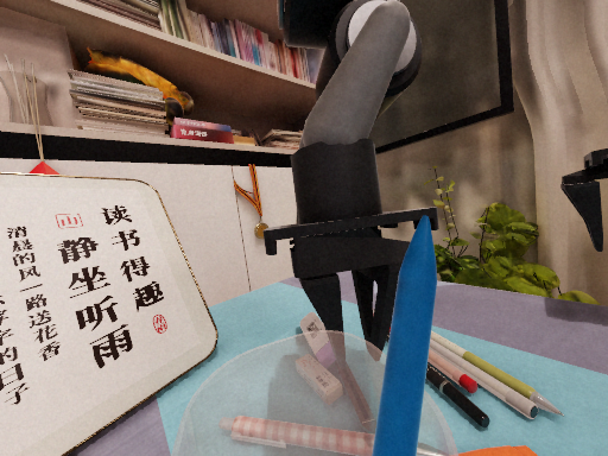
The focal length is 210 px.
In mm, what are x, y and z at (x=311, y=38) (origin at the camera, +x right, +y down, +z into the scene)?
(5, -129, 143)

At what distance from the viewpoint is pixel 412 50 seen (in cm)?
11.9

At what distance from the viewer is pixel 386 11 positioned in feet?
0.336

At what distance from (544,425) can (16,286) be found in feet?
1.292

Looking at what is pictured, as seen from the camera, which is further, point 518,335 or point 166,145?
point 166,145

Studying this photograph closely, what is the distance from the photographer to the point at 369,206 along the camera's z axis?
0.398 feet

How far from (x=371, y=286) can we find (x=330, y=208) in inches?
3.26

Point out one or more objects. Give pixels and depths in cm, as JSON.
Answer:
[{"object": "red gel pen", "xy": [460, 378], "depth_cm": 16.4}, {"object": "red hanging triangular ornament", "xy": [43, 166], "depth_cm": 38.1}, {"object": "blue pen", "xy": [404, 431], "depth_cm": 5.5}, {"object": "gold medal", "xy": [254, 182], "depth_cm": 64.5}, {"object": "potted plant", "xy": [506, 260], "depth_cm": 57.0}, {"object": "white green pen", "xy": [520, 388], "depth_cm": 14.8}]

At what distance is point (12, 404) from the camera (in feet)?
0.469

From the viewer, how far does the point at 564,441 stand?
0.124 metres

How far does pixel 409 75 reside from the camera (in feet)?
0.404

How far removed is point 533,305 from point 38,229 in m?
0.551

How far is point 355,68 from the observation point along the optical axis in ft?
0.353

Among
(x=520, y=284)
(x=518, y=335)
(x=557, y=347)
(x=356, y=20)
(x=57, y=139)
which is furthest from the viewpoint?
(x=520, y=284)

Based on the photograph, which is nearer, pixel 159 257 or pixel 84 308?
pixel 84 308

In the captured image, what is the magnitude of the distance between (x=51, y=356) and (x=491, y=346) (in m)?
0.383

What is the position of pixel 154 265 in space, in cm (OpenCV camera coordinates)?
(-17.5, 4.4, 24.6)

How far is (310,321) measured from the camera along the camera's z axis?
25.9 centimetres
